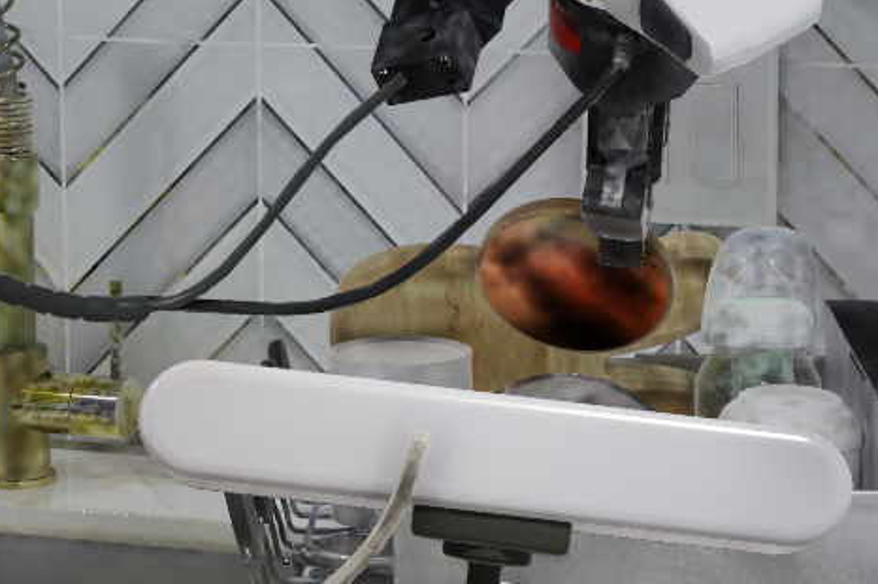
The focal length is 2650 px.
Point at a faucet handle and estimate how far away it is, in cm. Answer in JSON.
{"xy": [117, 394], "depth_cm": 176.4}
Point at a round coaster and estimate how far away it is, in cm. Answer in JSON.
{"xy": [551, 298], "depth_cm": 129.2}
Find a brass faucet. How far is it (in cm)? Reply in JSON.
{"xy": [17, 449], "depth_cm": 178.8}
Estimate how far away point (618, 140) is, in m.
1.17
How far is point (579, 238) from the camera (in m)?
1.26
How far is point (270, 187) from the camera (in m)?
1.83
